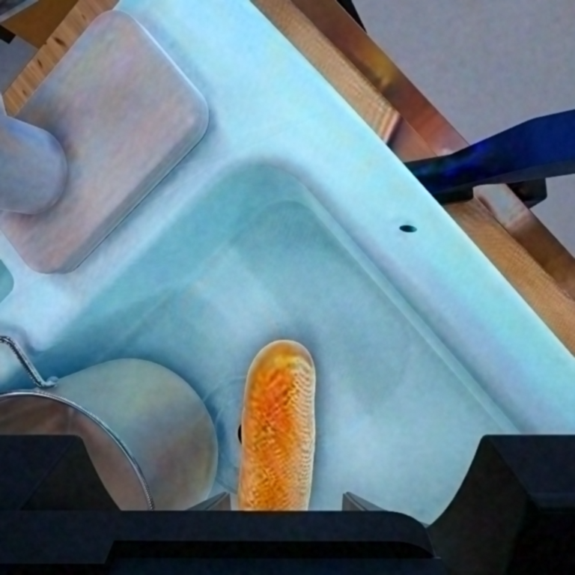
In which direction and by how much should the end effector translate sideways to align with the faucet at (98, 108)? (in millimetres) Return JSON. Positive means right.
=> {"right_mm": -62}
Where is the orange brown bread roll at (281, 387) relative to my fingertips, in my own frame? (in millimetres) Return JSON. Use signs: + is right and down and forward.
=> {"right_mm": -2, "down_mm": -29, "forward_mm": 30}
How far are the tips of the gripper jaws from point (153, 260)? (in millimetres) Return JSON.
=> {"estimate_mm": 103}
